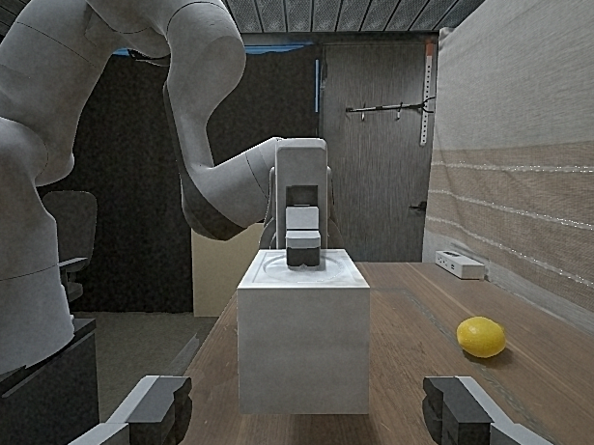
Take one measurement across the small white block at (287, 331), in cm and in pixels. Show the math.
True size ≈ 5.3 cm
Edge pixels: (237, 331), (369, 331)
Apparent size = 369 - 237 = 132 px
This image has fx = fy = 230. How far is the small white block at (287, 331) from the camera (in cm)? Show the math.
Depth = focal length * true size / apparent size = 230 * 5.3 / 132 = 9.2 cm
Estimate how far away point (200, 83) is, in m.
0.333
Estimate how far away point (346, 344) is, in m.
0.093
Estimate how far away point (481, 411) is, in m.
0.064
